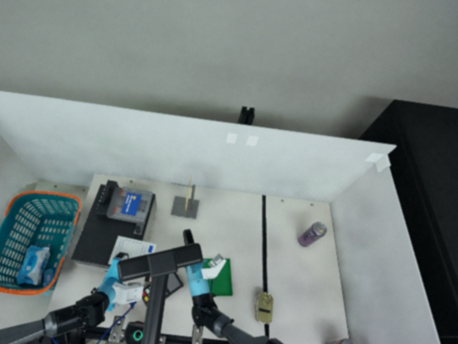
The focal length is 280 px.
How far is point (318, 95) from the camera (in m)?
1.84
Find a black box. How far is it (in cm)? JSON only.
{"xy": [105, 230], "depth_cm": 100.3}
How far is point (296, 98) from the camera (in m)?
1.87
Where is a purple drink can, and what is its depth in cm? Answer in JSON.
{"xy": [318, 232], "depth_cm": 105.7}
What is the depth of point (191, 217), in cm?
119.2
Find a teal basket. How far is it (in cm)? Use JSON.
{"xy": [57, 240], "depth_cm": 123.5}
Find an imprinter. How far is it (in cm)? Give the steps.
Location: (112, 209)
Endpoints: (100, 199), (147, 214)
Size in pixels = sqrt((147 - 100)^2 + (214 - 199)^2) = 49 px
Real size ≈ 17.4 cm
Depth = focal length * real size / size in pixels = 280 * 17.4 / 49 = 99.4 cm
